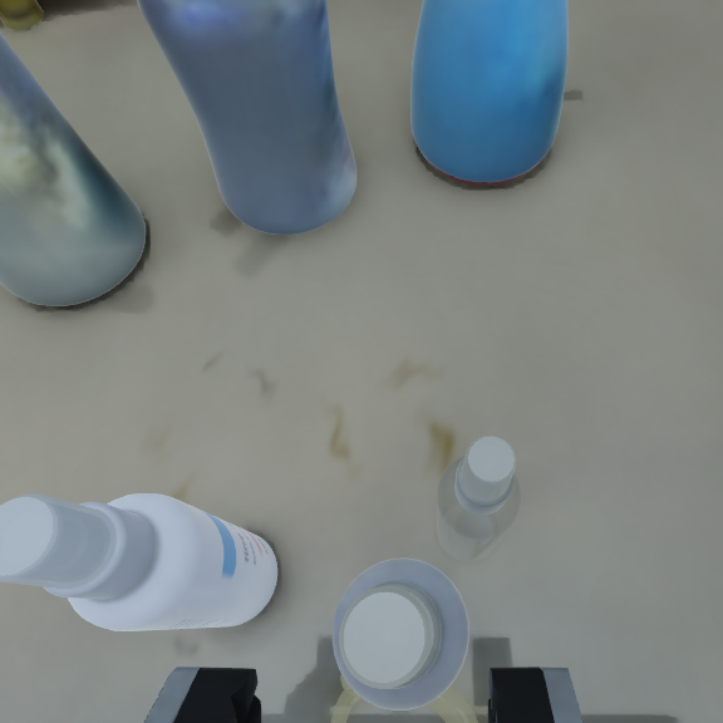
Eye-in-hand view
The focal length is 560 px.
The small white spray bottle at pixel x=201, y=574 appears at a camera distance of 15.8 centimeters.
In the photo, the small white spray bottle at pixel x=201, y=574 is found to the left of the gripper.
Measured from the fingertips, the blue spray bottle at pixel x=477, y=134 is 25.4 centimeters away.
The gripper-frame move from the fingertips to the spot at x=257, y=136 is 6.7 centimeters to the left, 11.3 centimeters up and 18.4 centimeters forward.
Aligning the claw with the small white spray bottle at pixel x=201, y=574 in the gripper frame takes 5.4 centimeters to the left and 1.2 centimeters down.
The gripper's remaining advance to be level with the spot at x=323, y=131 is 20.3 centimeters.
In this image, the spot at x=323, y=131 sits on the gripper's left.
